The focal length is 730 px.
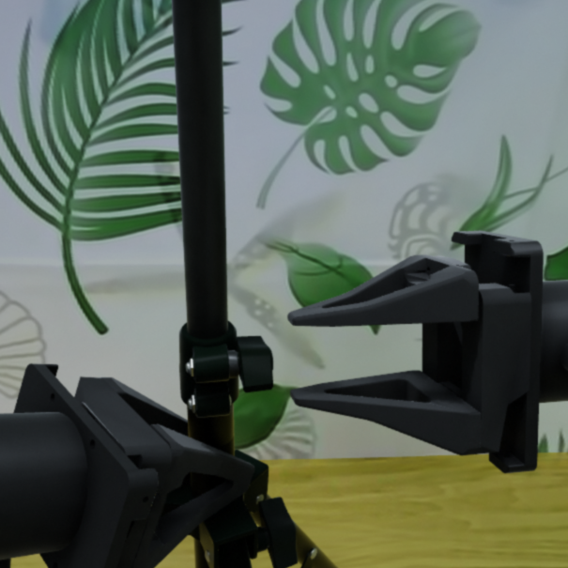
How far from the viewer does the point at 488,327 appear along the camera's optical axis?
302 mm

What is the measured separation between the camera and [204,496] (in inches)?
13.82

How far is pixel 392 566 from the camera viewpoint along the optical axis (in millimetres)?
586

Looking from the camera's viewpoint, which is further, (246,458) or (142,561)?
(246,458)

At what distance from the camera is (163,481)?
297mm

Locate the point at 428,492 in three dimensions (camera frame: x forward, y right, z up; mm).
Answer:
(661, 131, -189)

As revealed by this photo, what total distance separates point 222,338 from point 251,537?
0.349 ft

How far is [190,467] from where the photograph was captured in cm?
31.4

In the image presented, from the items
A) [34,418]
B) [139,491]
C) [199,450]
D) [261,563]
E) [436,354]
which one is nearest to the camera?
[139,491]

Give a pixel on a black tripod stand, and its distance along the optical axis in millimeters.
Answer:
(226, 535), 347 millimeters

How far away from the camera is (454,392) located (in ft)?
1.09

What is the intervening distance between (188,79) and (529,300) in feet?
0.54

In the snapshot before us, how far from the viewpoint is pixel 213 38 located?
10.63 inches

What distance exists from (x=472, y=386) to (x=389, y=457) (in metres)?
0.41

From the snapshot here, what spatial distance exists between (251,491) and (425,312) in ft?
0.49

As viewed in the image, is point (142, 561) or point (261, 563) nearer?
point (142, 561)

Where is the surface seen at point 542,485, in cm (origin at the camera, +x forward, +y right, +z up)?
(66.8, 23.6, -18.5)

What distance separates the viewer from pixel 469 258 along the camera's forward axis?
0.36 meters
